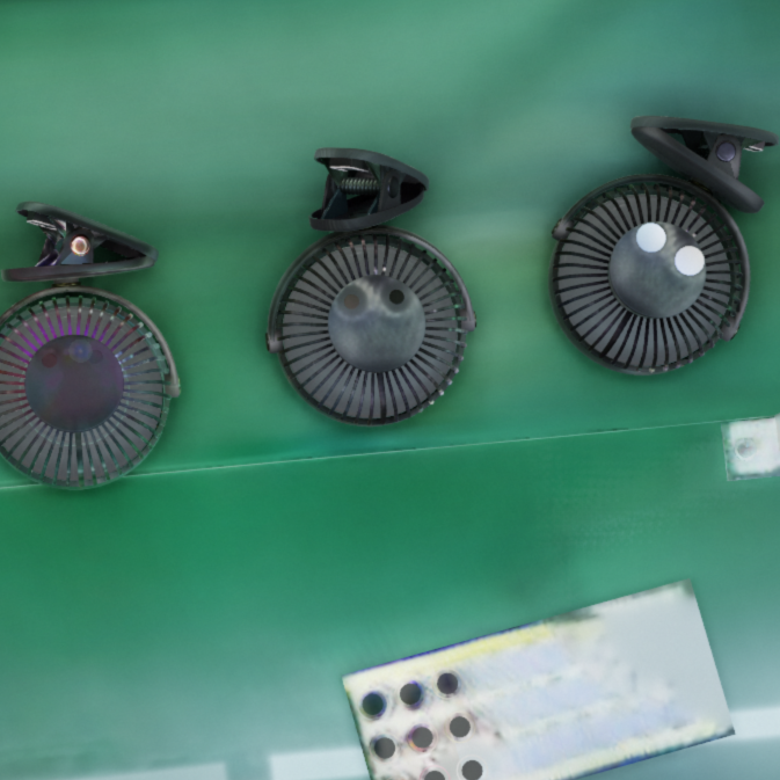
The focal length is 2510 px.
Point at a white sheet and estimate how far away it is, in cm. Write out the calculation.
Pixel: (566, 711)
Endpoints: (363, 754), (712, 655)
Size in pixels = √((712 - 363)² + (754 - 655)²) = 363 px
Actual size ≈ 28.3 cm
Distance from the camera = focal length × actual size / size in pixels = 2510 × 28.3 / 363 = 195.7 cm
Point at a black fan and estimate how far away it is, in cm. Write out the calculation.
Pixel: (648, 260)
Endpoints: (628, 374), (678, 117)
Size in pixels = √((678 - 628)² + (374 - 117)²) = 262 px
Actual size ≈ 20.1 cm
Distance from the camera = focal length × actual size / size in pixels = 2510 × 20.1 / 262 = 192.6 cm
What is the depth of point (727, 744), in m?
1.947
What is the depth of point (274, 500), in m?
1.951
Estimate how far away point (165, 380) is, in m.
1.929
